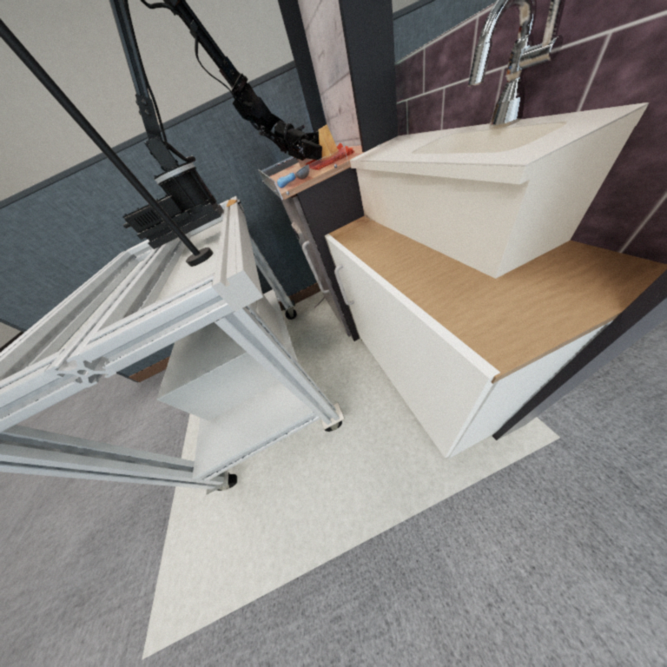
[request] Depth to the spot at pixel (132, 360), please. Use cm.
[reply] Approximately 23.9 cm.
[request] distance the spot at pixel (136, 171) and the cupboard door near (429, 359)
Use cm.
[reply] Roughly 102.4 cm in a straight line.
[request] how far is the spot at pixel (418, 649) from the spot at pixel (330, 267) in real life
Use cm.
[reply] Just about 79.8 cm.
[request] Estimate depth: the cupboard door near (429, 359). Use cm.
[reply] 27.9 cm or so.
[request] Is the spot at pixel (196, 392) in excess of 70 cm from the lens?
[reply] no
